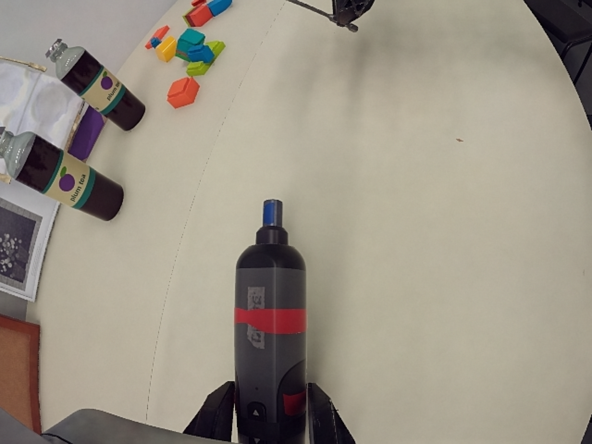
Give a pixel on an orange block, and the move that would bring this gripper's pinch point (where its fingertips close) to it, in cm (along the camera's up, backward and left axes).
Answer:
(184, 93), offset (23.5, -16.6, 12.3)

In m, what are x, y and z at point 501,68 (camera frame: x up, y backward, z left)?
(0.163, -0.192, -0.220)

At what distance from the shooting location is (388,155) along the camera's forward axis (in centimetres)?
20.1

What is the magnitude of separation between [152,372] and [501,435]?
29.9 centimetres

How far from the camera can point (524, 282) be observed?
0.139 m

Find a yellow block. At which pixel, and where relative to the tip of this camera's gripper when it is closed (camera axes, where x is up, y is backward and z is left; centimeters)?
(168, 53), offset (36.8, -24.4, 20.5)

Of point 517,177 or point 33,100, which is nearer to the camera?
point 517,177

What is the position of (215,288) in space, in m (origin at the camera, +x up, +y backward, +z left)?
(-0.054, -0.208, 0.065)

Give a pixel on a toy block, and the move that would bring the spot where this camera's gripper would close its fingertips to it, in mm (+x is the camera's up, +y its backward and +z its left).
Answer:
[212, 51], offset (320, -198, 106)

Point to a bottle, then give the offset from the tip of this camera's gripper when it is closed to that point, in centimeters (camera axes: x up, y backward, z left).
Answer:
(80, 68), offset (26.5, -9.8, 24.8)

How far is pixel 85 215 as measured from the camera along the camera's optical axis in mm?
304

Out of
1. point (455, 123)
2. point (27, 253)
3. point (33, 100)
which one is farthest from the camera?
point (27, 253)

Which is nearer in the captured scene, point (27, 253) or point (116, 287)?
point (116, 287)

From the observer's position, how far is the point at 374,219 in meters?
0.188

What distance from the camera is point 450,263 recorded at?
0.162 m

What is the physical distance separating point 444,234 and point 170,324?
0.774 feet

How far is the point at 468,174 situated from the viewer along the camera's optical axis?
176 millimetres

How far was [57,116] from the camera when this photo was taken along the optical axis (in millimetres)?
276

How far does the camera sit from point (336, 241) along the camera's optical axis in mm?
192

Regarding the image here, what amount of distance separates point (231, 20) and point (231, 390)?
19.53 inches

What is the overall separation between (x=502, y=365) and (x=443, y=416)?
54 mm
